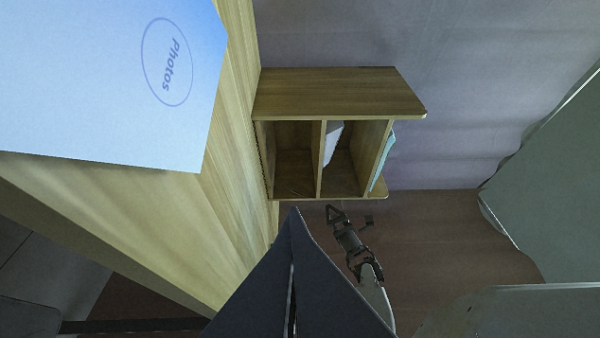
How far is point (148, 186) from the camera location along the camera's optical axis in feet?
0.465

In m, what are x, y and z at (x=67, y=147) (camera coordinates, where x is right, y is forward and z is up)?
(-0.077, 0.070, 0.007)

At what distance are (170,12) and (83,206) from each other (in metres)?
0.104

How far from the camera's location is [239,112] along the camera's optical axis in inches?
15.04

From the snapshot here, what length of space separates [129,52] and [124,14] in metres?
0.013

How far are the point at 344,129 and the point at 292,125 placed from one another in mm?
199

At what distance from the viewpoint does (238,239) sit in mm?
350

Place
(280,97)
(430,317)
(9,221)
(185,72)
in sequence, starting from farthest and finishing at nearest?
(9,221) > (280,97) > (430,317) > (185,72)

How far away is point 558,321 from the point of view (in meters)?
0.254

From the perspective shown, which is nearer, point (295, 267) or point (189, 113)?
point (295, 267)

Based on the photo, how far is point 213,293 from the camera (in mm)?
245

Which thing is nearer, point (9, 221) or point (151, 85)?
point (151, 85)

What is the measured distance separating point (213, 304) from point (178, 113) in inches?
8.78

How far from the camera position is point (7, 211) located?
86 millimetres

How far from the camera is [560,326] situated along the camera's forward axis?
251mm

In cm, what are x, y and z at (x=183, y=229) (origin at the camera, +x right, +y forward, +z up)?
(-10.1, 18.4, -5.2)

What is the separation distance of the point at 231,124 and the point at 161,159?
22.2 centimetres

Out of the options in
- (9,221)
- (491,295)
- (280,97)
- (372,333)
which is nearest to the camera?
(372,333)

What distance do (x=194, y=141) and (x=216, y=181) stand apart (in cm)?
11.9

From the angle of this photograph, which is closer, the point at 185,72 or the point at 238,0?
the point at 185,72

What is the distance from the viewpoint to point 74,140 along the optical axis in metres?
0.072

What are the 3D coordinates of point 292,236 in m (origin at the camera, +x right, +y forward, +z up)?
(-0.003, 0.079, -0.025)

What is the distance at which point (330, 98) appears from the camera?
524mm
